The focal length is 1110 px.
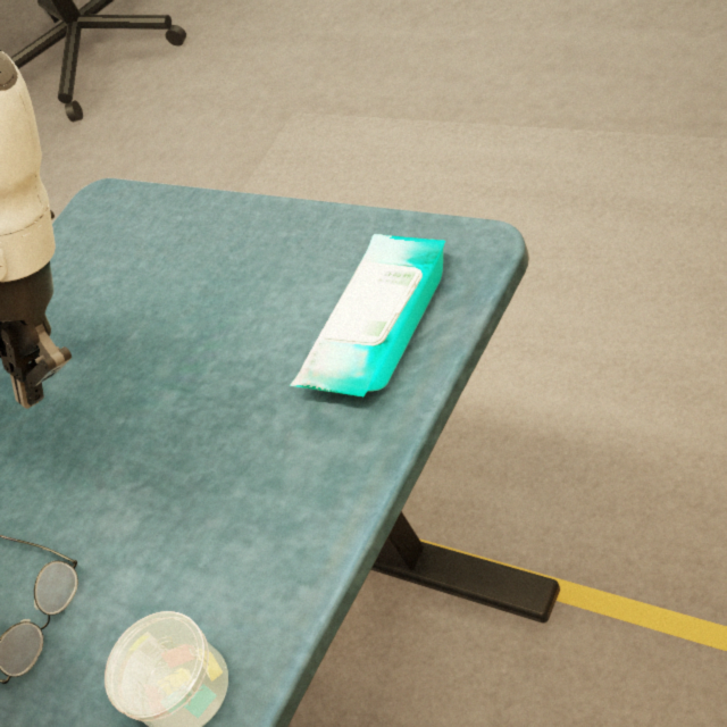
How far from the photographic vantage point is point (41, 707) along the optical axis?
1.081 meters

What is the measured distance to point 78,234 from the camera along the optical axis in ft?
5.006

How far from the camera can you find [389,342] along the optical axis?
3.811 ft

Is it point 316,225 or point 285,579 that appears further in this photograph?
point 316,225

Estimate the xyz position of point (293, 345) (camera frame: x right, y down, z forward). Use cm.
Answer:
(-7.9, -2.0, 125.8)

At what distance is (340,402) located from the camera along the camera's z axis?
1183 millimetres

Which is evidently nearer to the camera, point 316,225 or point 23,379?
point 23,379

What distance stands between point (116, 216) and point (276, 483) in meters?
0.554

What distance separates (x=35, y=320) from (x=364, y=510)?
36.1 centimetres

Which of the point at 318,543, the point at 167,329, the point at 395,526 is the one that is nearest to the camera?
the point at 318,543

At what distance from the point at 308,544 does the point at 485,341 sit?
0.953 feet

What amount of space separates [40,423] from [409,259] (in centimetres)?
48.4

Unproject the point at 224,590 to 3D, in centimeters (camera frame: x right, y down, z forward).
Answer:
(-13.6, 22.2, 109.0)

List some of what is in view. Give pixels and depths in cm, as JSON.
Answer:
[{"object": "eyeglasses", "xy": [15, 640], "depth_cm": 109.5}]

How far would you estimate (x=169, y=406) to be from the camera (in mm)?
1268

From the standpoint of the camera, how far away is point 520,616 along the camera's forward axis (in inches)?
69.95

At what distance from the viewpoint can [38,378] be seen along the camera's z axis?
0.986 m

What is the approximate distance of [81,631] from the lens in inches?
44.09
